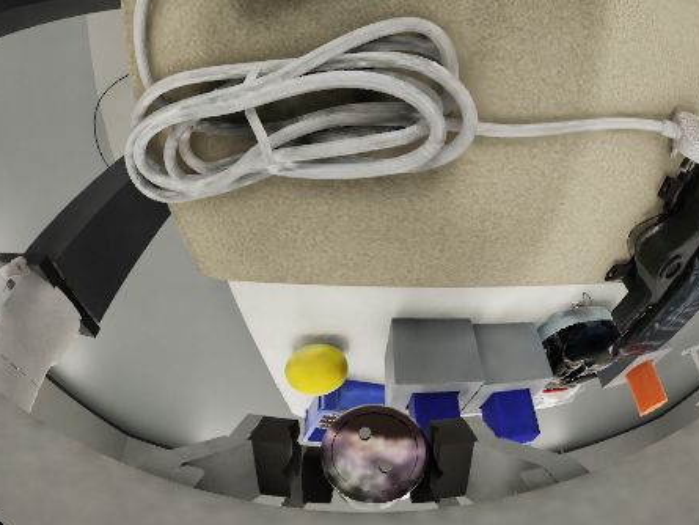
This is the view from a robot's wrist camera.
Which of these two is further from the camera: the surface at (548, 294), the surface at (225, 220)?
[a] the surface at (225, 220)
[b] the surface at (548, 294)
b
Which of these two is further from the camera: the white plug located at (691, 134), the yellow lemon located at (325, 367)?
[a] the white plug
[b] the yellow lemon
b
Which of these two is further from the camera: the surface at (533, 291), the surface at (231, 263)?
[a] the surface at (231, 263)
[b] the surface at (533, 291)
b
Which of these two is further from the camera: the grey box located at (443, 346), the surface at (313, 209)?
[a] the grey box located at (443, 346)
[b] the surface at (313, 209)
a
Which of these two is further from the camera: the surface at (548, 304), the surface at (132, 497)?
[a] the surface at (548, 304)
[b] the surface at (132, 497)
a
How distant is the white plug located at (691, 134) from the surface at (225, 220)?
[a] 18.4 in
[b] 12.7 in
b
